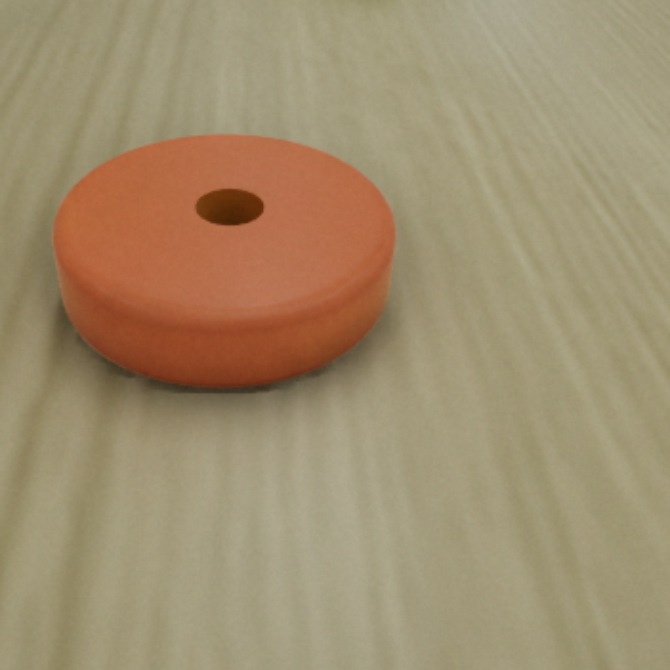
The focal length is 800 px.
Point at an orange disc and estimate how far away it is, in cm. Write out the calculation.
Position in the image: (182, 256)
Opposite edges: (55, 260), (393, 260)
Size in the image = 393 - 55 = 338 px
True size ~ 3.4 cm
Distance = focal length * true size / size in the image = 800 * 3.4 / 338 = 8.0 cm
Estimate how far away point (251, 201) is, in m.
0.091
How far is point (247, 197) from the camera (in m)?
0.091
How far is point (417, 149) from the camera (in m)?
0.126
